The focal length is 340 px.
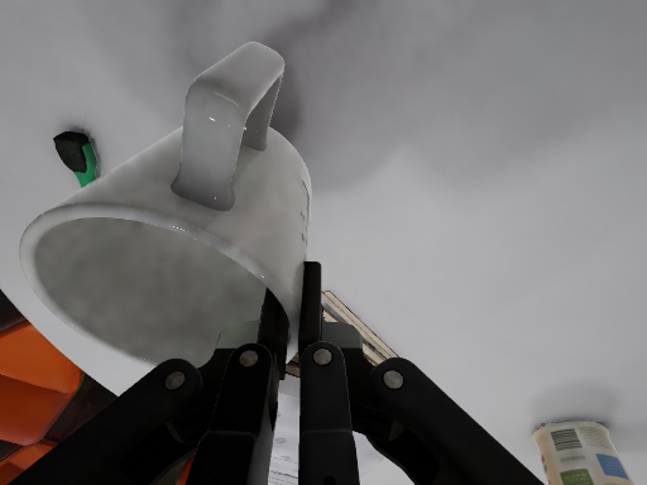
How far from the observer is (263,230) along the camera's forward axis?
0.105m

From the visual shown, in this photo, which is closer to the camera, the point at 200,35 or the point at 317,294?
the point at 317,294

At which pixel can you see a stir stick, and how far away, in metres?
(372, 334), 0.316 metres

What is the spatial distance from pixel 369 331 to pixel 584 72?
0.237 meters

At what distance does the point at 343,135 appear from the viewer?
0.206 meters

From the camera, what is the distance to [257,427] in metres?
0.077

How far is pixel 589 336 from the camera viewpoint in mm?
289

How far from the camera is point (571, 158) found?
0.652 ft

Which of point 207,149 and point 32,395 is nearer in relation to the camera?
point 207,149

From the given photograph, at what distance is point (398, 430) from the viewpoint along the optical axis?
0.299ft

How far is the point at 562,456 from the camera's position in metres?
0.352

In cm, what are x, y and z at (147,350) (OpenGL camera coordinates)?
(-7.7, -4.7, -14.9)

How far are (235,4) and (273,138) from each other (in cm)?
7.9

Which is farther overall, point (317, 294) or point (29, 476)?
point (317, 294)

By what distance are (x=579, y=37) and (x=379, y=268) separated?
0.176 metres

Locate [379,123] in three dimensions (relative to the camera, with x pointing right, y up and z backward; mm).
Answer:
(33, 69, -199)

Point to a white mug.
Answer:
[226, 214]

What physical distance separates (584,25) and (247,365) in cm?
20.8

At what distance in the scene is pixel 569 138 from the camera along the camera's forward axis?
192mm
